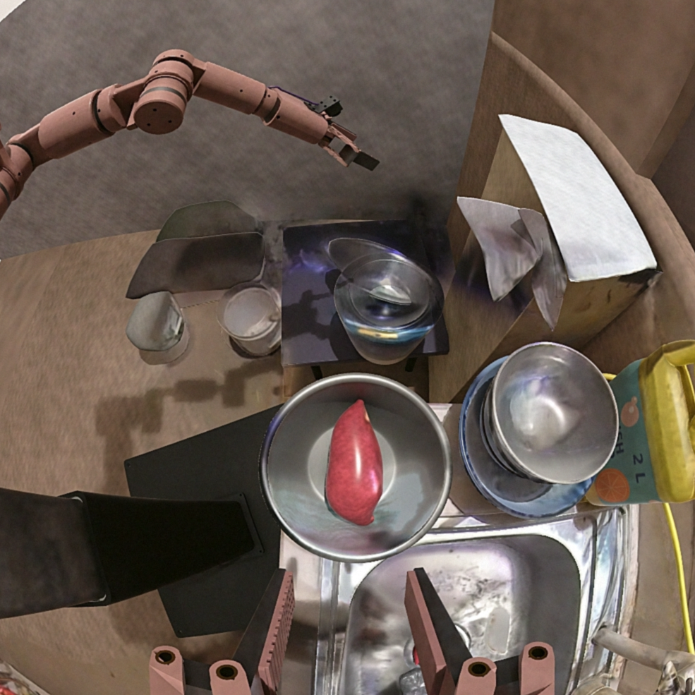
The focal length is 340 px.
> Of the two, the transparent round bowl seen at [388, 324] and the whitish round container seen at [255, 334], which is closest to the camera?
The transparent round bowl is the nearer one.
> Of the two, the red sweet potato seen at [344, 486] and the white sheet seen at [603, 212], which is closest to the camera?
The red sweet potato is the nearer one.
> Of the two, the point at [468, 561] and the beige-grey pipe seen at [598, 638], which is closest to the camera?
The beige-grey pipe seen at [598, 638] is the nearer one.
